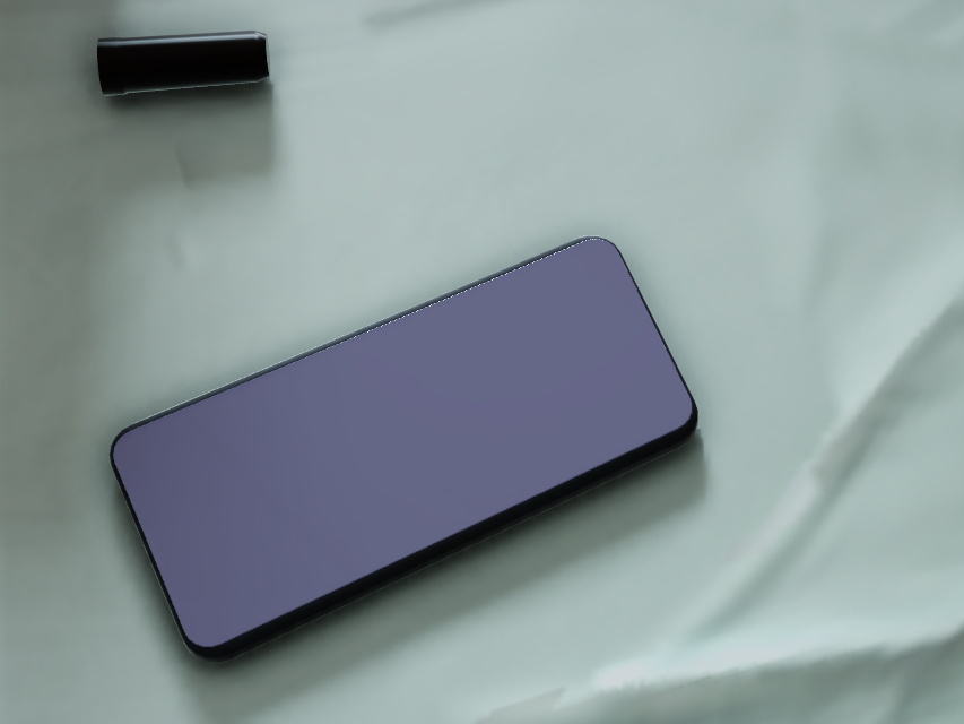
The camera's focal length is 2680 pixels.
Input: how wide the black marker cap located at x=171, y=69 is?
Output: The black marker cap located at x=171, y=69: about 0.6 inches.
Input: Give me a length estimate for the purple phone located at x=384, y=466.
Output: About 5.8 inches.
Input: What would the black marker cap located at x=171, y=69 measure tip to tip?
Output: Around 1.9 inches long.
